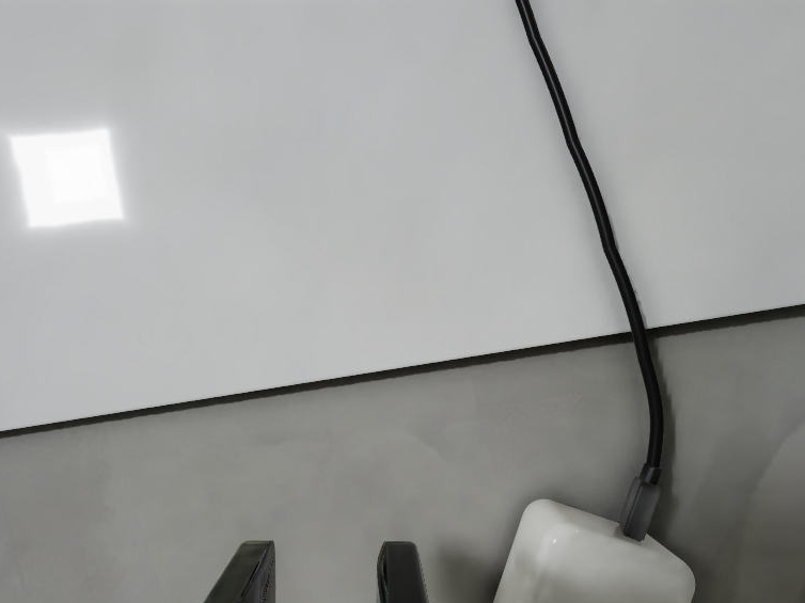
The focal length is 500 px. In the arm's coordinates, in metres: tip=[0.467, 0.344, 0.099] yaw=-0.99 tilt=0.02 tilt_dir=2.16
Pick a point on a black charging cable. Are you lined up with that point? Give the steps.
Black charging cable: pixel (613, 260)
Where the gripper would land: (350, 495)
Gap right in the picture ≈ 0.083 m
Gap up in the picture ≈ 0.077 m
Picture right, in the arm's axes = (cos(yaw), sin(yaw)) = (cos(-0.99), sin(-0.99)) = (0.549, -0.836)
Picture up, in the arm's axes = (-sin(yaw), cos(yaw)) = (0.836, 0.549)
Move = gap right × picture right + gap up × picture up = 0.083 × (0.549, -0.836) + 0.077 × (0.836, 0.549) = (0.110, -0.027) m
Target = tip + move = (0.467, 0.344) + (0.110, -0.027) = (0.577, 0.317) m
Distance to move = √(0.110² + (-0.027)²) = 0.113 m
Lined up (within 0.02 m)? 0.113 ≥ 0.02, so no
